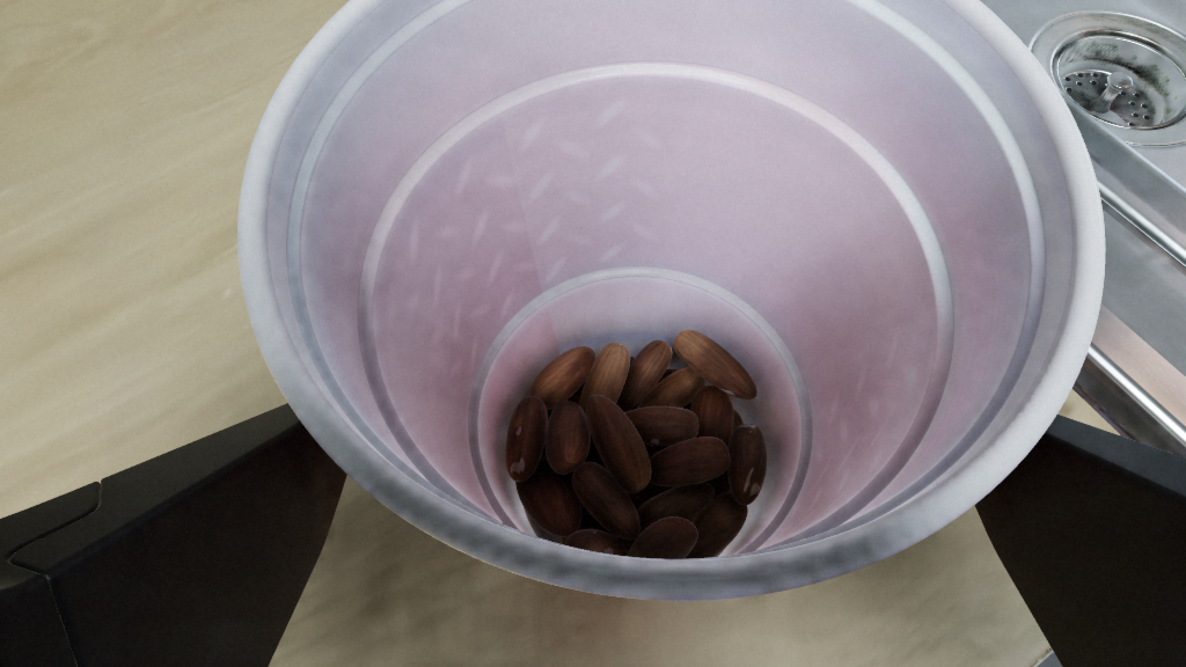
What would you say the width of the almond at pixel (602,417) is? About 0.01 m.
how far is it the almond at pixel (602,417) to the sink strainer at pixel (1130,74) About 0.52 m.
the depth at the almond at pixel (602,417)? About 0.17 m.
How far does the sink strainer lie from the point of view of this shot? About 0.50 m.
